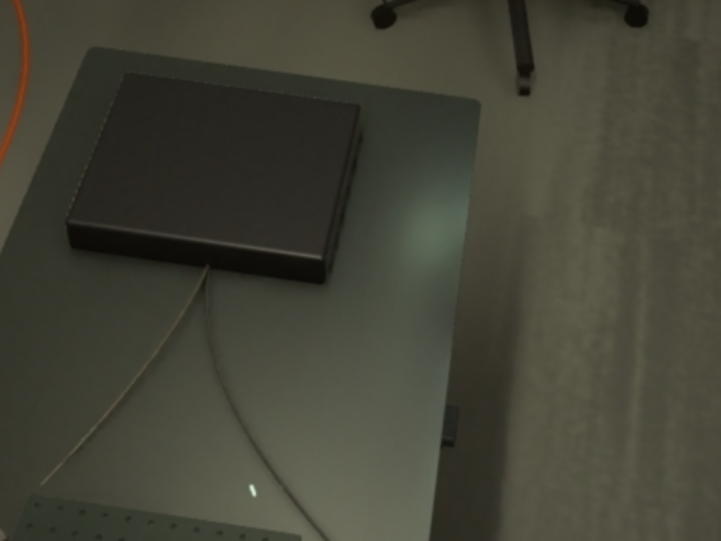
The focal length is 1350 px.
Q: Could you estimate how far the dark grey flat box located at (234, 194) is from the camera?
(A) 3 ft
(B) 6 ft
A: B
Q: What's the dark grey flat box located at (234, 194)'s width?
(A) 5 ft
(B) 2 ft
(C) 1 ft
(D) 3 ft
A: C
